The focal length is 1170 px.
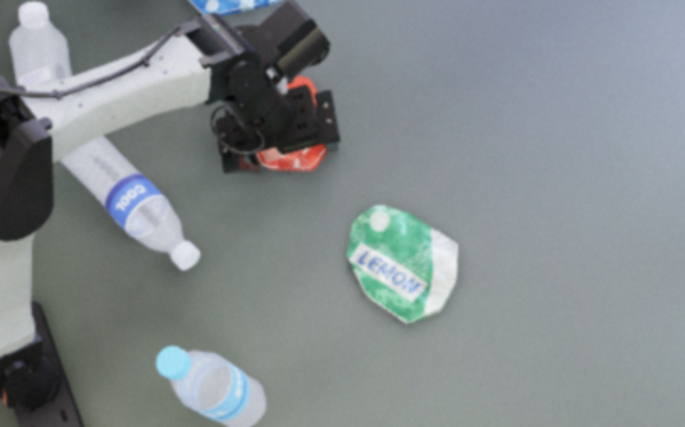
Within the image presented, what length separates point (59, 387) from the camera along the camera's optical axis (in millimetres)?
1368

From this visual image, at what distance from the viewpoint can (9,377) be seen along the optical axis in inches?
49.52

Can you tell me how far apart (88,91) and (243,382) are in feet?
1.162

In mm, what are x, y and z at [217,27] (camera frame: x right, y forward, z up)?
(-124, 1160, 185)

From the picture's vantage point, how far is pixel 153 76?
3.622 ft

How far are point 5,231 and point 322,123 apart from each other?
39.4 cm

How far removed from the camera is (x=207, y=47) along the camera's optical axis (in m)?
1.150

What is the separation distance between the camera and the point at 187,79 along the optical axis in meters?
1.122

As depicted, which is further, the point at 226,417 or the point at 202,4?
the point at 202,4

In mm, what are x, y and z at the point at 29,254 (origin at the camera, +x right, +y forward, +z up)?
(-311, 1165, -41)

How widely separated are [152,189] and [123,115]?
0.974ft

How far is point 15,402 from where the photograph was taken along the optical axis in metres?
1.302

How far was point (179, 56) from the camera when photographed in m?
1.125

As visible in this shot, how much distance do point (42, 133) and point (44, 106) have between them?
3.7 centimetres

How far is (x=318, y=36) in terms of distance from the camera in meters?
1.224

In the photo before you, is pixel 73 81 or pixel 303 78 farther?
pixel 303 78

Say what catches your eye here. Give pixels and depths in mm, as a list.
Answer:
- clear bottle [206,389]: 1165 mm
- flattened green can [391,274]: 1305 mm

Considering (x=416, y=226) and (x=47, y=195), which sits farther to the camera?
(x=416, y=226)
